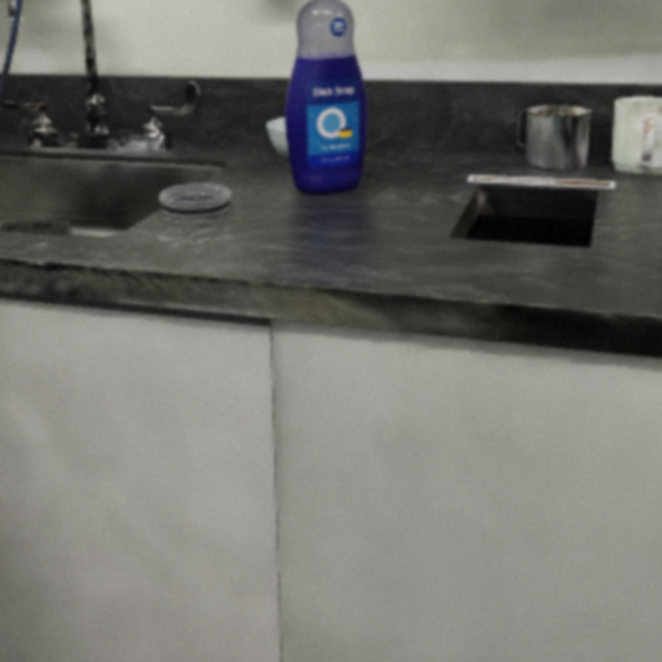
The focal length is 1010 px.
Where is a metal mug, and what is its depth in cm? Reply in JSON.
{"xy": [555, 122], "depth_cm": 133.7}
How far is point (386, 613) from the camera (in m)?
1.06
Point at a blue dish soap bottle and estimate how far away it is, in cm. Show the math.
Position in the image: (323, 108)
Opposite edges: (286, 94), (365, 94)
Size in pixels = 365 - 286 = 79 px
True size ≈ 10.1 cm
Distance = focal length × true size / size in pixels = 1010 × 10.1 / 79 = 129.1 cm
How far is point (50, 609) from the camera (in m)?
1.23
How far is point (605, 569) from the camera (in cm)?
95.7
